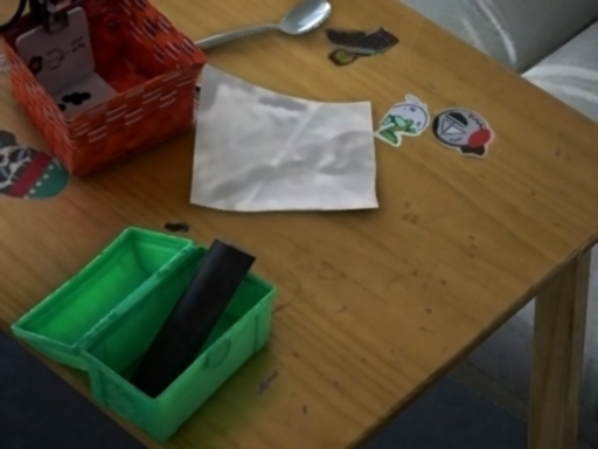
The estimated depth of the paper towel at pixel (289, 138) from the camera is six feet.
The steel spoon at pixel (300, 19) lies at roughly six feet from the camera.
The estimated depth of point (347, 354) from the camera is five feet.
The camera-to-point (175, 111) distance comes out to six feet.
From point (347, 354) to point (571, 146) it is one foot.
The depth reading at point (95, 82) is six feet.
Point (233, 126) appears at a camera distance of six feet.
